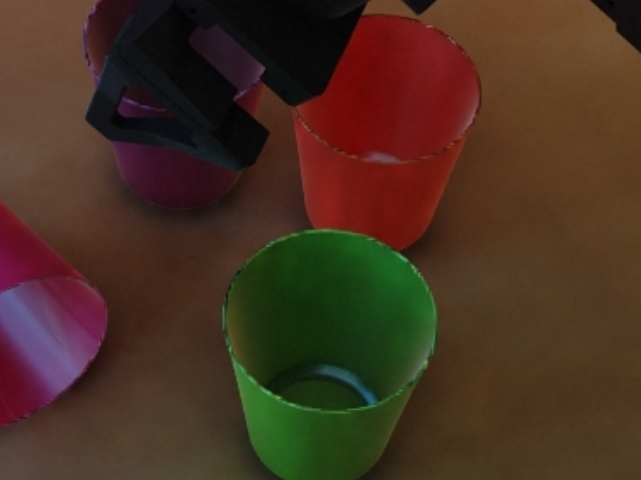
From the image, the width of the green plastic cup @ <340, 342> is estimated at 7.6 cm.
